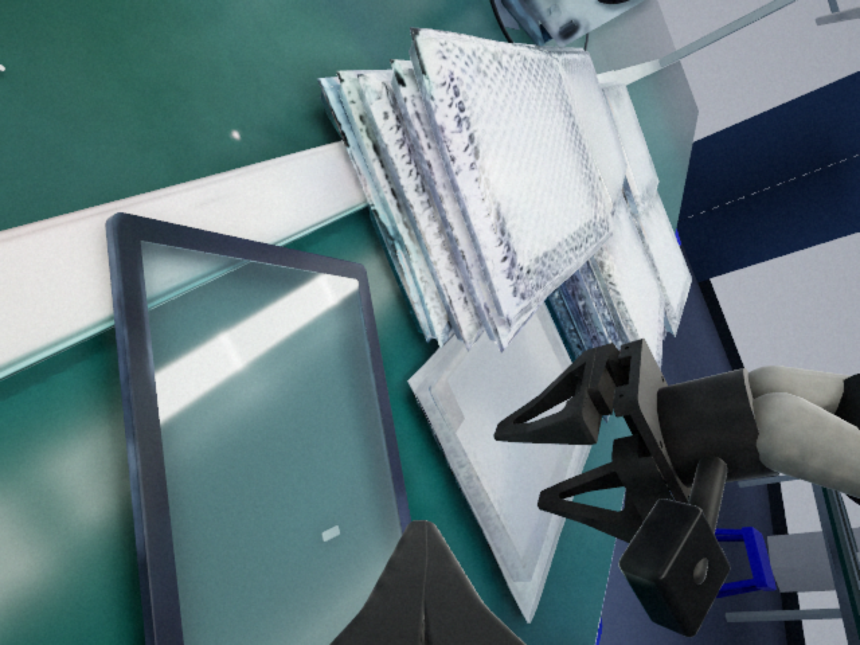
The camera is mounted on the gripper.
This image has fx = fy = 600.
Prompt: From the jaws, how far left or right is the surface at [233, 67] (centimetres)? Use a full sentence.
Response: The arm's lateral step to align the jaws with the surface at [233, 67] is 10.3 cm left.

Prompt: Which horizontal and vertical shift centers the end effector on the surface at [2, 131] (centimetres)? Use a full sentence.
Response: Depth aside, aligning with the surface at [2, 131] needs a move of 15.7 cm left and 6.5 cm up.

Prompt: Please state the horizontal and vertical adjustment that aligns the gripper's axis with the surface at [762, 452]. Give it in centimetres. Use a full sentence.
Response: To center the surface at [762, 452] on the tool axis, the gripper moves 16.9 cm right and 8.5 cm down.

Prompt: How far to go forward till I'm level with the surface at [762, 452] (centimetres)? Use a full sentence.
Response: To be level with the surface at [762, 452], the gripper must still advance 15.8 cm.

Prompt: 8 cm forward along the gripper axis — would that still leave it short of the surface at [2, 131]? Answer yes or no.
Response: Yes

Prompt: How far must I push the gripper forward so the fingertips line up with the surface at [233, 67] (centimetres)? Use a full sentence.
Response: For the fingertips to be even with the surface at [233, 67], the arm must advance 29.3 cm.

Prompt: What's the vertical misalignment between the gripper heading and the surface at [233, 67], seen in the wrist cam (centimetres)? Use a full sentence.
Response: In the wrist view, the vertical jog that puts the tool tip in line with the surface at [233, 67] is 9.2 cm up.

